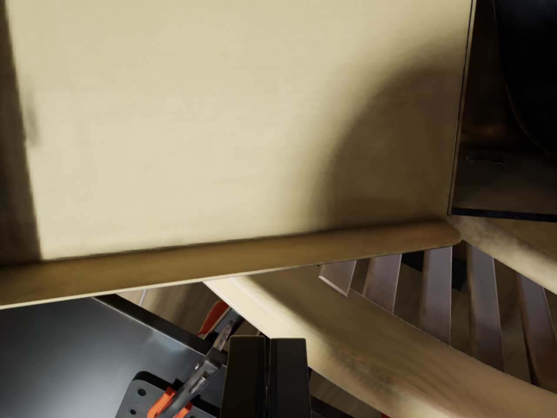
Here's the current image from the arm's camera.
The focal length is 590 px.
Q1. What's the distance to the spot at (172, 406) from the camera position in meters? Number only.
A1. 0.486

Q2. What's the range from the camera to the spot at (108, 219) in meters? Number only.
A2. 0.259

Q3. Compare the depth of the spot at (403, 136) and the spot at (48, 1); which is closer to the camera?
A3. spot at (48, 1)

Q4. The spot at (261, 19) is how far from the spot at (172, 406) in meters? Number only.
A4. 0.349

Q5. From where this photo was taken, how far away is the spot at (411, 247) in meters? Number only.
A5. 0.274

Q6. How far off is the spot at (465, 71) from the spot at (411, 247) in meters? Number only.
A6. 0.088

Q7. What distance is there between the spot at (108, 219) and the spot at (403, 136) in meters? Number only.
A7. 0.142

